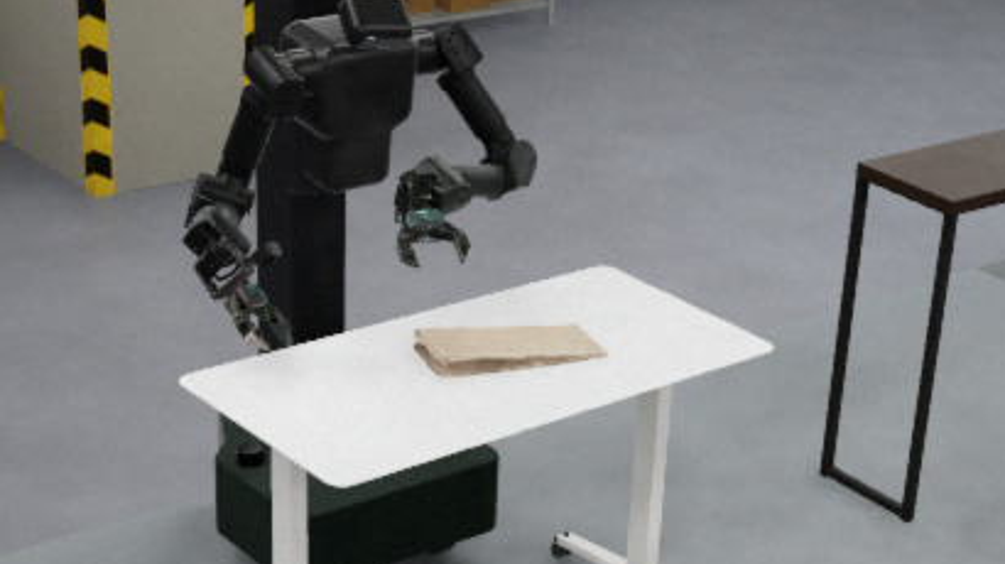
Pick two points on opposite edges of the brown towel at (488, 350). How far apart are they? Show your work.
Real size ~ 40.4 cm
Edges: (416, 352), (602, 348)
Apparent size = sqrt((602 - 416)**2 + (352 - 348)**2) = 186 px
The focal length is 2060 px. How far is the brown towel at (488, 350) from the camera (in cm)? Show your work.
Distance from the camera = focal length * real size / apparent size = 2060 * 40.4 / 186 = 447.4 cm
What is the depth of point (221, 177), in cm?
457.4
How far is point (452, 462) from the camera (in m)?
5.04
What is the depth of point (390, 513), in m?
4.91
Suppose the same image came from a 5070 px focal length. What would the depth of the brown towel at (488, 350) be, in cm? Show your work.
Distance from the camera = focal length * real size / apparent size = 5070 * 40.4 / 186 = 1101.2 cm
